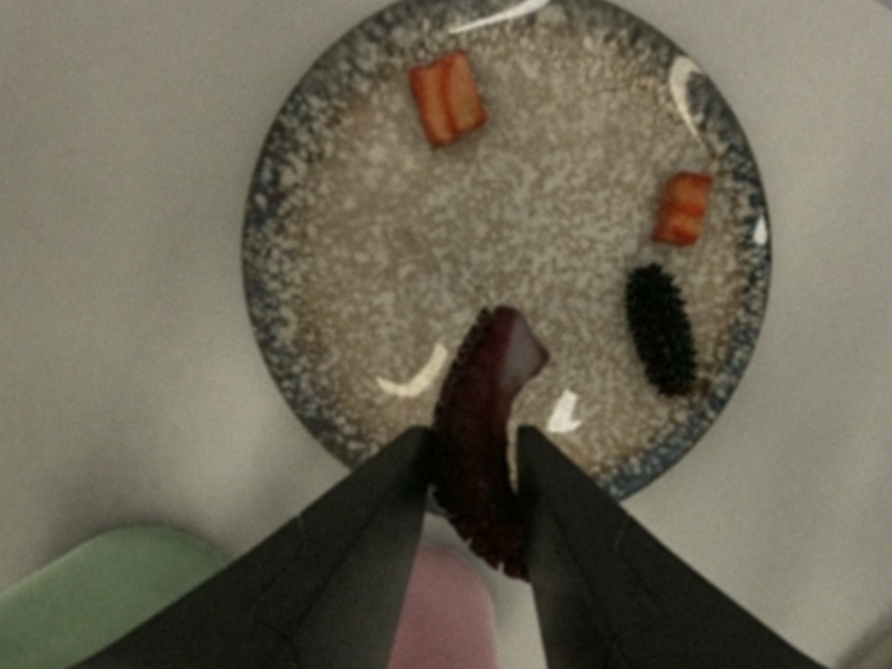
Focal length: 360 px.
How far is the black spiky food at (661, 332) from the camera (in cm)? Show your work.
Actual size ≈ 7.5 cm
Edge pixels: (643, 266), (680, 396)
Size in the image = √((680 − 643)² + (396 − 266)²) = 135 px
Depth = focal length × actual size / size in the image = 360 × 7.5 / 135 = 20.0 cm
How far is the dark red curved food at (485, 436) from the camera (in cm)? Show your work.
Actual size ≈ 5.5 cm
Edge pixels: (475, 556), (497, 304)
Size in the image = √((497 − 475)² + (556 − 304)²) = 253 px
Depth = focal length × actual size / size in the image = 360 × 5.5 / 253 = 7.8 cm
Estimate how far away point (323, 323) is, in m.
0.189
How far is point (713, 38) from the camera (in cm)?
21.0
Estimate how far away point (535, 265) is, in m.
0.199
